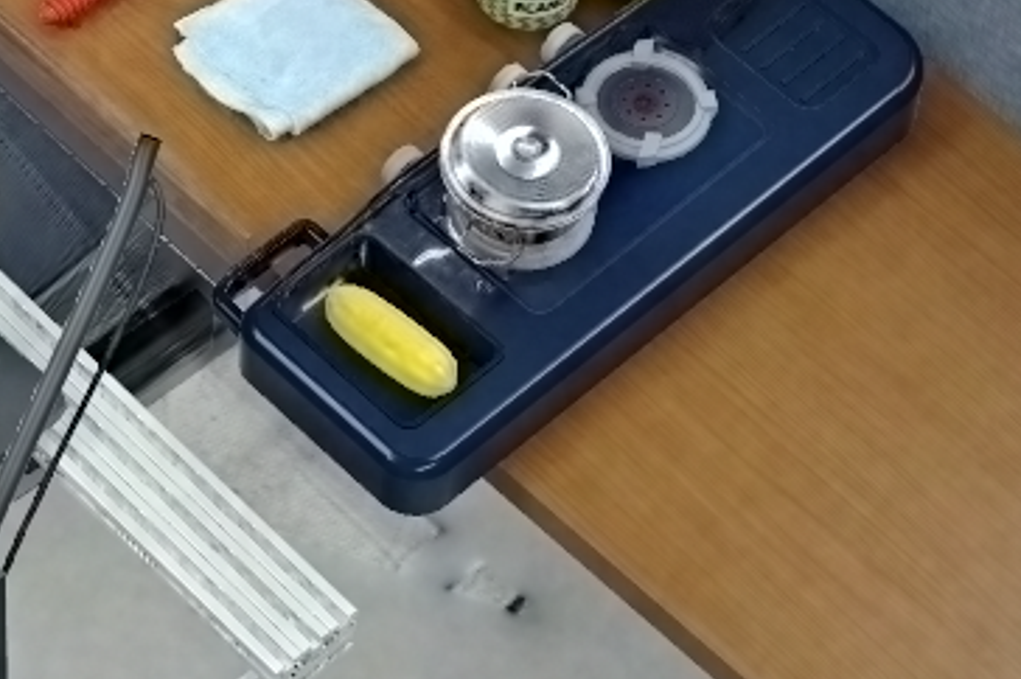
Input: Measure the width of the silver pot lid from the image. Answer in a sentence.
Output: I'd estimate 0.3 feet.
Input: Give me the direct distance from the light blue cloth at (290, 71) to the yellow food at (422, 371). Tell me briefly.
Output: roughly 0.8 feet
